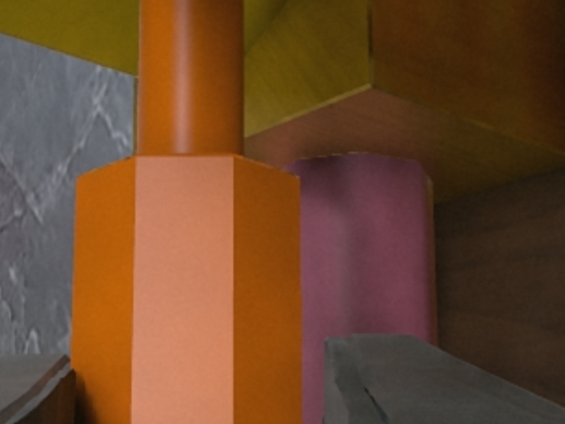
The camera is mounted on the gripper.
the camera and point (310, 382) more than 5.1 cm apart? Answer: Yep.
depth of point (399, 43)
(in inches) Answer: 4.6
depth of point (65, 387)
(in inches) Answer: 2.5
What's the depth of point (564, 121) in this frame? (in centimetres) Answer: 13.2
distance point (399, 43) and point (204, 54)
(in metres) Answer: 0.047
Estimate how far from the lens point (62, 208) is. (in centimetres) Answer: 23.6
